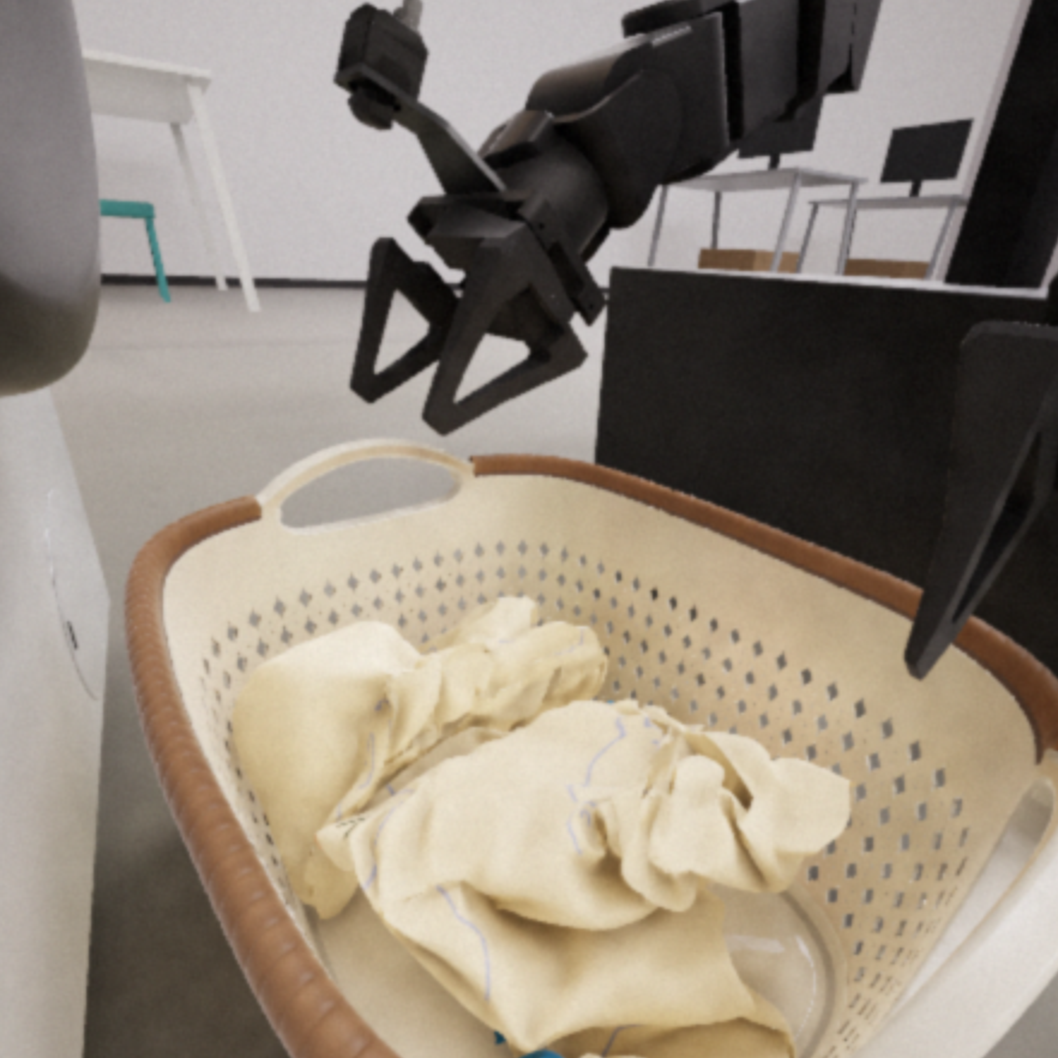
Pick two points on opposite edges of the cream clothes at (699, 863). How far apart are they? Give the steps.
Physical span ≈ 13.7 cm
Opposite edges: (480, 1017), (830, 772)
Span in pixels = √((830 − 480)² + (1017 − 772)²) = 427 px
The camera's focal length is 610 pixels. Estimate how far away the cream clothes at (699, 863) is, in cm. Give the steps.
Distance = focal length × physical span / span in pixels = 610 × 13.7 / 427 = 19.6 cm
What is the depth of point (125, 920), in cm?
25.7
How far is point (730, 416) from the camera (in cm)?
48.2
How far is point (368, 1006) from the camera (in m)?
0.229
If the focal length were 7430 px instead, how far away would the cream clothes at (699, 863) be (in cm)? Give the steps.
Distance = focal length × physical span / span in pixels = 7430 × 13.7 / 427 = 238.4 cm
